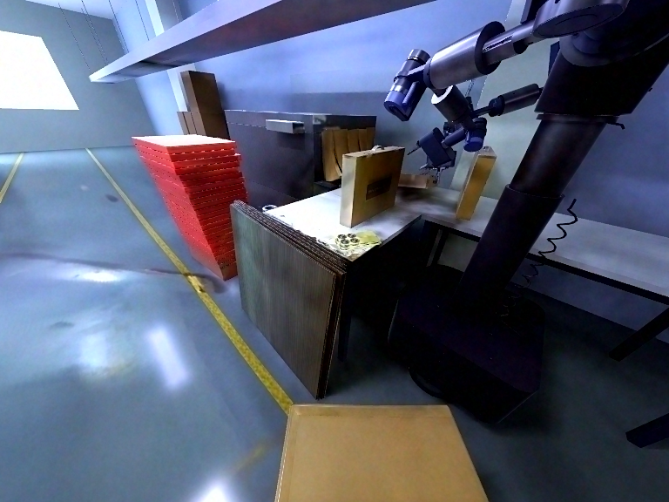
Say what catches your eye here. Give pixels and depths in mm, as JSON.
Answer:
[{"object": "flat carton", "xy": [304, 302], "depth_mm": 859}, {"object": "brown cardboard box", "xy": [371, 196], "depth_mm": 1002}]

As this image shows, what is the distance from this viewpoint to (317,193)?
153.5cm

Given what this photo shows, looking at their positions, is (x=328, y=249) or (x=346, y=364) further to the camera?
(x=346, y=364)

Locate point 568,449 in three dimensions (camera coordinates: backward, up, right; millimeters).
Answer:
(-912, -858, 1012)

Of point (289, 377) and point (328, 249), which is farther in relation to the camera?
point (289, 377)

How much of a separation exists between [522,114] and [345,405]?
166.7cm

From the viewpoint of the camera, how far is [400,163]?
3.573 ft

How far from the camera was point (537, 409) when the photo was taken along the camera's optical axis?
103.5cm

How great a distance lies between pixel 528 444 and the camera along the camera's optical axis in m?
0.923

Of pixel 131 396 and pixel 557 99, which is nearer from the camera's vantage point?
pixel 557 99

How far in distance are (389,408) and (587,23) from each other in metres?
0.797

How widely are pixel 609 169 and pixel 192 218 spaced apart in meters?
2.632

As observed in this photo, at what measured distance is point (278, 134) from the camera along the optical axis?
5.174ft

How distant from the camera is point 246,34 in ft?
5.412

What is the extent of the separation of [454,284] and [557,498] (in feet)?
2.792

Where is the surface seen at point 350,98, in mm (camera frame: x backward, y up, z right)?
(-2157, 1565, 165)

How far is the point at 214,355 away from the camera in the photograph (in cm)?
120.8

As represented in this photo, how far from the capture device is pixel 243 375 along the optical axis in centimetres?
112.2
